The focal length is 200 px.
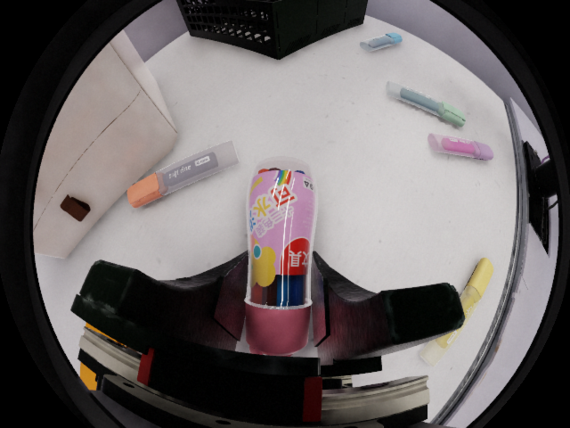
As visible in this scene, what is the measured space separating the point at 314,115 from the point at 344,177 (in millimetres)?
76

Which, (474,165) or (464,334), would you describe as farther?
(474,165)

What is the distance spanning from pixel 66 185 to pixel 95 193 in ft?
0.127

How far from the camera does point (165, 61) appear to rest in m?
0.248

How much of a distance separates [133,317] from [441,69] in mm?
476

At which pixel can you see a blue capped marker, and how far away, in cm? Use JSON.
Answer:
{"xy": [378, 44], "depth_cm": 21.0}

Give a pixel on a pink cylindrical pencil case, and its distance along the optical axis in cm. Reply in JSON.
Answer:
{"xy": [270, 193], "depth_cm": 11.6}

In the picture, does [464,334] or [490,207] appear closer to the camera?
[464,334]

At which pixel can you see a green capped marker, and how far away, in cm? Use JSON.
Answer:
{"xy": [429, 103], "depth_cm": 17.4}

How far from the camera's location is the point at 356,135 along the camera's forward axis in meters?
0.181

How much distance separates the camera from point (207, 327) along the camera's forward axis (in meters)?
0.069

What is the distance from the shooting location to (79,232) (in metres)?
0.157

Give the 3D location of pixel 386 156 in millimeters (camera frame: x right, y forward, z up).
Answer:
(99, 174, 56)

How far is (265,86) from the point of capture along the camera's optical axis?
8.05 inches

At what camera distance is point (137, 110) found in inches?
4.81

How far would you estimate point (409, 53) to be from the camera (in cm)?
22.9

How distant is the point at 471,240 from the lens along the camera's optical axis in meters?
0.147

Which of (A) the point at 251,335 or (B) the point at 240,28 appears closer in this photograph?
(A) the point at 251,335

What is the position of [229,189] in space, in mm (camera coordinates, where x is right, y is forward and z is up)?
(-49, 171, 22)

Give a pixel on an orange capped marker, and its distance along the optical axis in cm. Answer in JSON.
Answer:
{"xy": [215, 153], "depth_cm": 16.2}

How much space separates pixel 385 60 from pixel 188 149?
1.016 ft

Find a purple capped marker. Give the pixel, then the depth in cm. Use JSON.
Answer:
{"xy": [451, 146], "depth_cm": 15.6}
